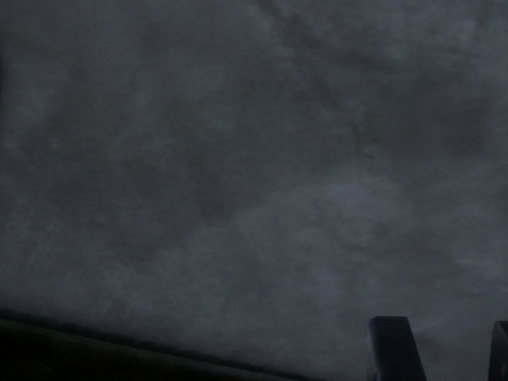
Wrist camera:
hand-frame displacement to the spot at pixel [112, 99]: Left by 9.5 centimeters; up by 2.0 centimeters; forward by 16.8 centimeters
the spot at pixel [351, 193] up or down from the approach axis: Down
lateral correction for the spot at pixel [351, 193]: Left by 0.6 centimeters
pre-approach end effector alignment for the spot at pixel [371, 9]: Left by 0.3 centimeters; up by 5.5 centimeters
